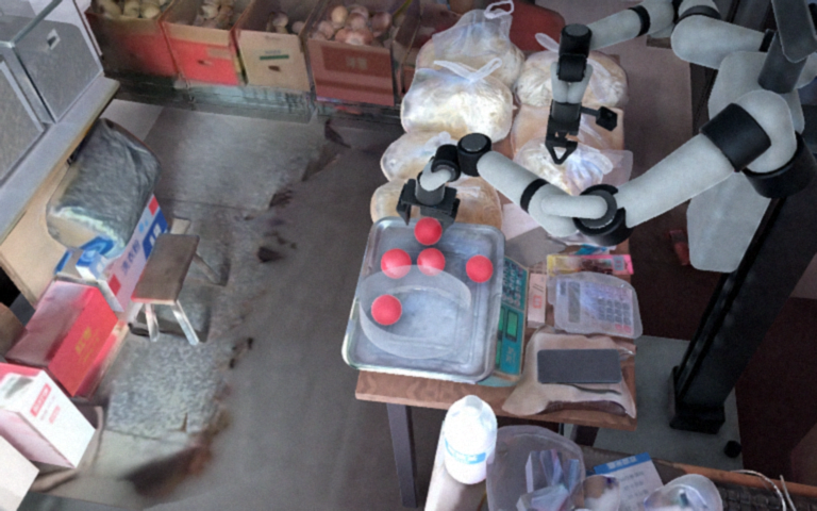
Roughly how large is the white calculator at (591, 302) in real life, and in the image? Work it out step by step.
True size ≈ 19.4 cm
Opposite edges: (547, 299), (638, 307)
Apparent size = √((638 - 547)² + (307 - 299)²) = 91 px
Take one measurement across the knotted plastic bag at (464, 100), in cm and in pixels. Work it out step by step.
True size ≈ 28.8 cm
Opposite edges: (402, 100), (512, 100)
Apparent size = 512 - 402 = 110 px
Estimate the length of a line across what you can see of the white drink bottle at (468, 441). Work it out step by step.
True size ≈ 8.1 cm
Opposite edges: (444, 441), (495, 441)
Apparent size = 495 - 444 = 51 px
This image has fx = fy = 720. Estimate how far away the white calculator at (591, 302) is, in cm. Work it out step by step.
Depth = focal length × true size / apparent size = 720 × 19.4 / 91 = 153.5 cm
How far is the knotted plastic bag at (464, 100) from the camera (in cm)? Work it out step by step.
Depth = focal length × true size / apparent size = 720 × 28.8 / 110 = 188.5 cm
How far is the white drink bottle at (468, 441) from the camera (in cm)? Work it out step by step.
Depth = focal length × true size / apparent size = 720 × 8.1 / 51 = 114.4 cm
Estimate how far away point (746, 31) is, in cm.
130.2
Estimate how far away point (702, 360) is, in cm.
177.8
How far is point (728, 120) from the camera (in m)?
1.053
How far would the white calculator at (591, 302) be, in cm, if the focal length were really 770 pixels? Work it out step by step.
Depth = focal length × true size / apparent size = 770 × 19.4 / 91 = 164.2 cm
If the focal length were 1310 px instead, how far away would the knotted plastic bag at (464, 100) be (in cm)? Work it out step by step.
Depth = focal length × true size / apparent size = 1310 × 28.8 / 110 = 343.0 cm
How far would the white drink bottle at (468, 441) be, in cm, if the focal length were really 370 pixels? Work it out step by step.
Depth = focal length × true size / apparent size = 370 × 8.1 / 51 = 58.8 cm
